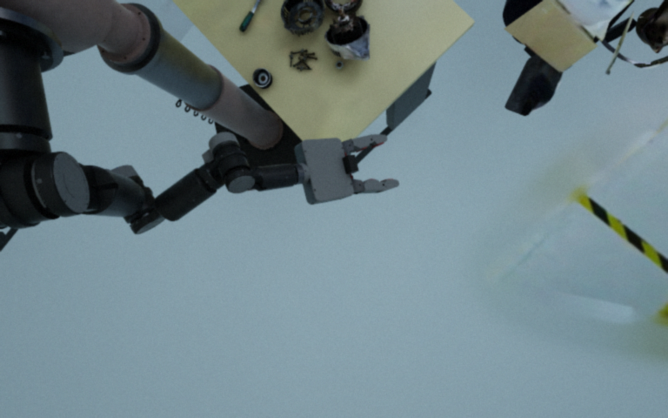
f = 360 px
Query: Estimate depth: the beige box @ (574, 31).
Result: 116.0 centimeters
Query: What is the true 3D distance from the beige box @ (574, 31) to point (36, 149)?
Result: 145.5 centimeters
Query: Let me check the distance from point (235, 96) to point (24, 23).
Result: 77.2 centimeters
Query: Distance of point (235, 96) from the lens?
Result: 124.0 centimeters
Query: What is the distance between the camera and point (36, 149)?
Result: 49.8 centimeters
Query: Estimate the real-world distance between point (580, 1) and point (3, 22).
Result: 146.8 centimeters
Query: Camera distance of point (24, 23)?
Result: 48.5 centimeters
